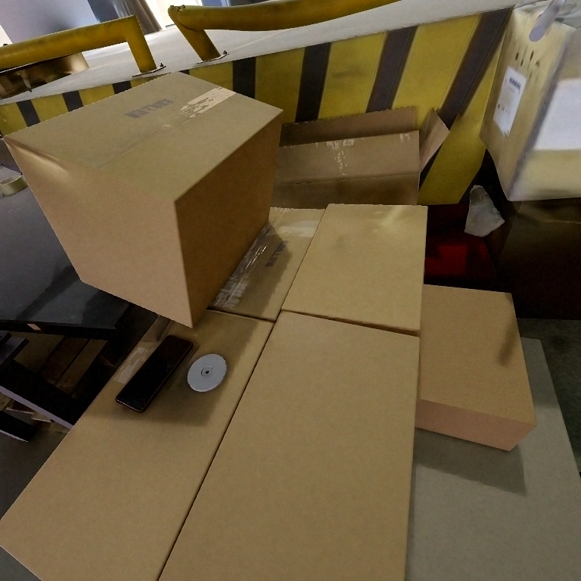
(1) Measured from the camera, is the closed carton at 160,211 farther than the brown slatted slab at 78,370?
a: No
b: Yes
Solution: a
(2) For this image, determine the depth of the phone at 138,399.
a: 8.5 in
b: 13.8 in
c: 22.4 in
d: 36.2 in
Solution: c
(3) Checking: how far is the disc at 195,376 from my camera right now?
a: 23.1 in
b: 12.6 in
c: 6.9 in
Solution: a
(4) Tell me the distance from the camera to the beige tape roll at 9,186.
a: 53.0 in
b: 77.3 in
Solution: a
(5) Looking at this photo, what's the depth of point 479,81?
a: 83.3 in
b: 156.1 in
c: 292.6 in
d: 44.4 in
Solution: d
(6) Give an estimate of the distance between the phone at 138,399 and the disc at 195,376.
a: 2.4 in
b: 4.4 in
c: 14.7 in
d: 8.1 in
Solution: b
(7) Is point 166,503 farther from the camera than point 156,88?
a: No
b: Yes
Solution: a
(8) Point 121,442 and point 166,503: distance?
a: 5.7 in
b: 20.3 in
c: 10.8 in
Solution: a
